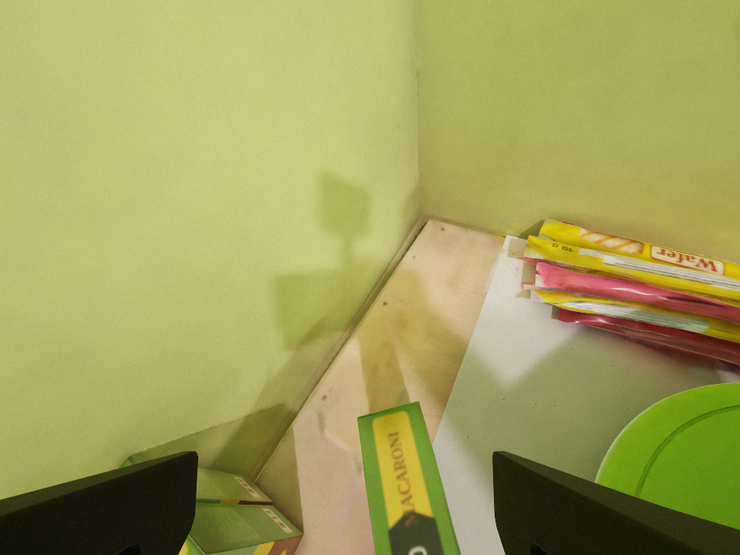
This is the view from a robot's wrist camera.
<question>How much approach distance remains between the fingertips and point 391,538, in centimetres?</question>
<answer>7.5cm</answer>
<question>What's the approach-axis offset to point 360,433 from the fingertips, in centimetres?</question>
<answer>10.1cm</answer>
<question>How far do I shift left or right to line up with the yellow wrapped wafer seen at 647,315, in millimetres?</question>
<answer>right 280mm</answer>
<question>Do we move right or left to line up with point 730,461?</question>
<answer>right</answer>
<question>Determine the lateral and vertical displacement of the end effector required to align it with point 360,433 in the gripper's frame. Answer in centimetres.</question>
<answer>left 0.2cm and down 4.4cm</answer>
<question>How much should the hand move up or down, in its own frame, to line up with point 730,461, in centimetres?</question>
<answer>down 7.9cm</answer>
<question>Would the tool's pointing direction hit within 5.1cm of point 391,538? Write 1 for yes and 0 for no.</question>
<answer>0</answer>
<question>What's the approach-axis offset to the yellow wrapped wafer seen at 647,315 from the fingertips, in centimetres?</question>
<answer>23.3cm</answer>
